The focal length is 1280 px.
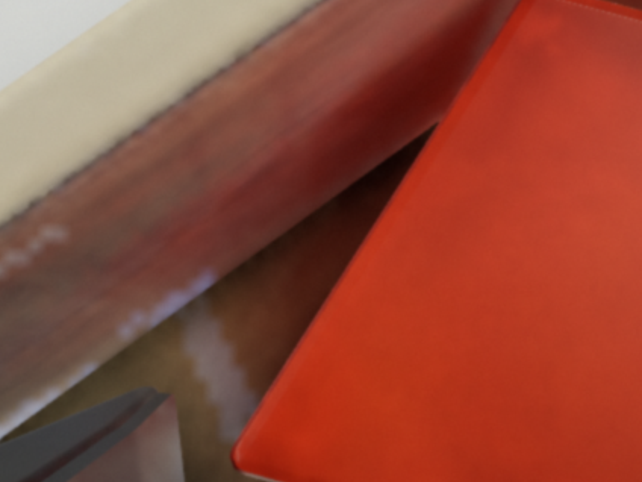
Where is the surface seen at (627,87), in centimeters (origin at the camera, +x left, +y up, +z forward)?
(-1.7, 0.8, 7.0)

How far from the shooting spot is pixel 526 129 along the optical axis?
0.070m

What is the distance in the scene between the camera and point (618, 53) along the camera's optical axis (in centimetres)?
7.1

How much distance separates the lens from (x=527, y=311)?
0.227ft

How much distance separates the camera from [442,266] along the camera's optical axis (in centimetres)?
6.9

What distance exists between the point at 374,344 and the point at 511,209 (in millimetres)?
10

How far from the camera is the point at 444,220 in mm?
70

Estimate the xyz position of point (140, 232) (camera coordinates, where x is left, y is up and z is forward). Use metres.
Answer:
(0.010, 0.000, 0.069)

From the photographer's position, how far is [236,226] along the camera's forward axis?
0.292 ft

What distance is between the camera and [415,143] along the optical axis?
11.0 centimetres

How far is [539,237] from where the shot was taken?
0.070 m

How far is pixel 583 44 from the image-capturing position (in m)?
0.071

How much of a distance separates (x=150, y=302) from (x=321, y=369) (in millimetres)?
28

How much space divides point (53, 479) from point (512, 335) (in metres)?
0.026

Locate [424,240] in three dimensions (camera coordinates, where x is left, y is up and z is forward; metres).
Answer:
(-0.006, 0.000, 0.070)
